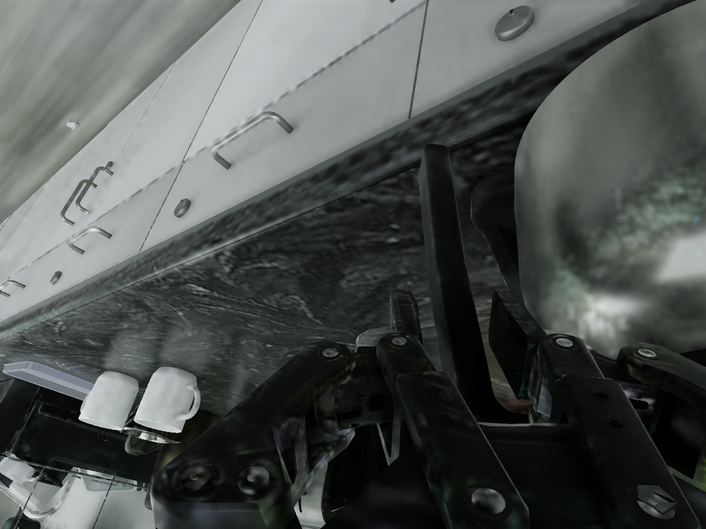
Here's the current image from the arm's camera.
To be level with the spot at (498, 279), the gripper must still advance 199 millimeters.
The end effector points straight at the spot at (524, 157) after shifting 42 millimeters to the right and 50 millimeters up.
Looking down the gripper's axis, the fingertips are behind the spot at (412, 226) by 173 millimeters.
With respect to the gripper tips, the lateral displacement of the spot at (498, 279) is 78 millimeters to the right.
The gripper's remaining advance to be level with the spot at (524, 157) is 65 millimeters.
